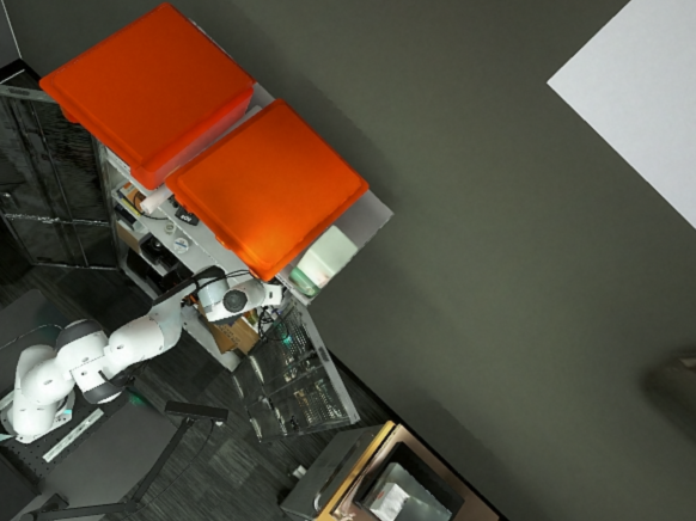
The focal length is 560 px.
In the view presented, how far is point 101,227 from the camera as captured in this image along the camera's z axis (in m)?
2.558

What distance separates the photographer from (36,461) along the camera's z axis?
6.188ft

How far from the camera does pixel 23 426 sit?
1.585 metres

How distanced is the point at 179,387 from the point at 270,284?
1684 millimetres

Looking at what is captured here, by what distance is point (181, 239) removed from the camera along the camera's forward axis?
232.7 centimetres

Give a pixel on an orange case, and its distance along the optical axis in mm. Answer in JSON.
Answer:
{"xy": [303, 184], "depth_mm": 1583}

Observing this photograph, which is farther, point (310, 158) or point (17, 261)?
point (17, 261)

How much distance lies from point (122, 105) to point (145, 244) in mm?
1216

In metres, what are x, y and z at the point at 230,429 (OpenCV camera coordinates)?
(-0.659, 0.945, 3.177)

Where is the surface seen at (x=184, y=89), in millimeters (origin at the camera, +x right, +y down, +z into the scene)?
(-439, -461, 1535)

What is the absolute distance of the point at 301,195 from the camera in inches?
61.84

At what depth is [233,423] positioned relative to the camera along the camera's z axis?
10.475ft

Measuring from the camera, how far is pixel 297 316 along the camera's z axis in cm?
173.3

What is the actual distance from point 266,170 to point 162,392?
6.600 feet

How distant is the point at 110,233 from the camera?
102.11 inches

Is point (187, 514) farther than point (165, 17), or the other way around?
point (187, 514)

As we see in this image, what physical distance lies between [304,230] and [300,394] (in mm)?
740

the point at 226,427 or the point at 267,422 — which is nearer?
the point at 267,422
